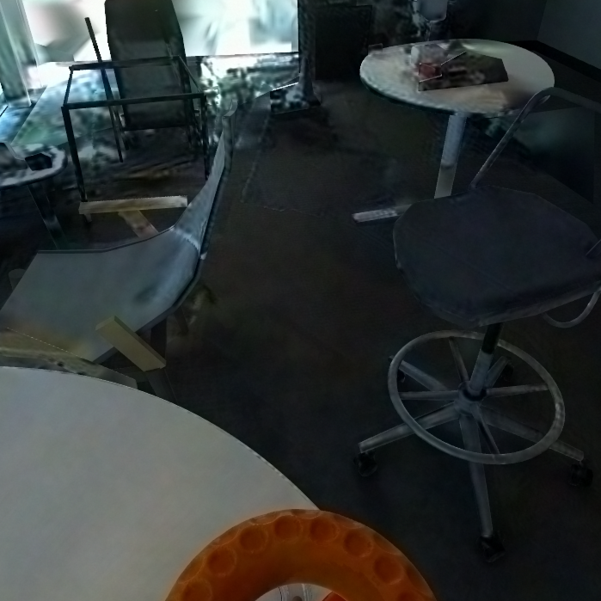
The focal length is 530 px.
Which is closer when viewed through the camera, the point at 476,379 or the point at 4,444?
the point at 4,444

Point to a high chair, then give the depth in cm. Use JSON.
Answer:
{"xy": [484, 238], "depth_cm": 133.4}

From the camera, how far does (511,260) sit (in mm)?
1259

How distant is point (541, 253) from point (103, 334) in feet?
3.705

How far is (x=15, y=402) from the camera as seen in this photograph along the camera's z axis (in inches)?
20.51

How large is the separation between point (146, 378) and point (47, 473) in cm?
109.3

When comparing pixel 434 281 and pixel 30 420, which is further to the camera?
pixel 434 281

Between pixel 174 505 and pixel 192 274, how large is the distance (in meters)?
1.025

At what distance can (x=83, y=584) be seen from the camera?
1.290 ft

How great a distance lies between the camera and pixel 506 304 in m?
1.135

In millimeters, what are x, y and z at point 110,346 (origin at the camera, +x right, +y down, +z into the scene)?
(-529, 126, 1474)

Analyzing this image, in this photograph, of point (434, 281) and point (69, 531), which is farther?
point (434, 281)

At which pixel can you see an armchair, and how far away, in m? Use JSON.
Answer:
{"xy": [96, 303], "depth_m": 1.686}

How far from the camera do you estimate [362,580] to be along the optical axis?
0.165 meters

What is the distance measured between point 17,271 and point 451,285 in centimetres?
150.4

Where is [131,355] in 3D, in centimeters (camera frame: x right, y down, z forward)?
(-46.2, 15.0, 145.5)

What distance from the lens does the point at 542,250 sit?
1.293 m

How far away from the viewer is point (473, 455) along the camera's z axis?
1.404 m

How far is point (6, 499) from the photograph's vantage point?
0.443 metres
